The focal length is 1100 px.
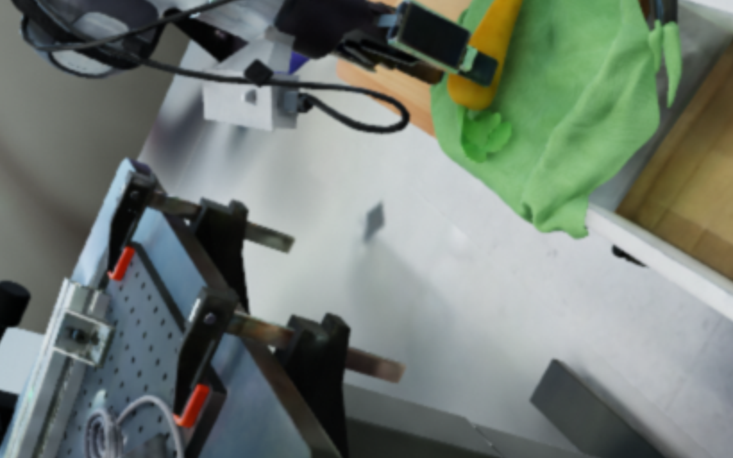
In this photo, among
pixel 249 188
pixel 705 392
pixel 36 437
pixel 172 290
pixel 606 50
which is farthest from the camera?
pixel 249 188

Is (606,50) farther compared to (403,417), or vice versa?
(403,417)

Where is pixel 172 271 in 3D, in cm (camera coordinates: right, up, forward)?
(-17.2, -3.7, 97.0)

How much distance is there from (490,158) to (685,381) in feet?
2.137

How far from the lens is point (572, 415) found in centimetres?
147.3

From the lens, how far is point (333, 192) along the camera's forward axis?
89.85 inches

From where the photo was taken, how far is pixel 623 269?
5.017 ft

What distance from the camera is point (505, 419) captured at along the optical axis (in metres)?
1.631

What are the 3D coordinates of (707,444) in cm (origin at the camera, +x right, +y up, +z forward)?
(39.7, -25.3, 132.7)

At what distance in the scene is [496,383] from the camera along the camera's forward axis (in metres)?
1.672

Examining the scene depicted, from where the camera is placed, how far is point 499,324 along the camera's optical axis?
1.708 meters

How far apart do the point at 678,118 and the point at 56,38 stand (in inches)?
17.54

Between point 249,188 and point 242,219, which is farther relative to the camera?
point 249,188

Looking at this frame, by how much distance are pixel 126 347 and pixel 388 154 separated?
1.222m

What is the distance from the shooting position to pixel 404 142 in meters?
2.106

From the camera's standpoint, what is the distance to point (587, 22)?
2.606ft

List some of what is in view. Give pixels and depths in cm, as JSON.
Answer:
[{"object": "carrot plush toy", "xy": [494, 27], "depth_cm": 86.1}]

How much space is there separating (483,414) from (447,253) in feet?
1.037
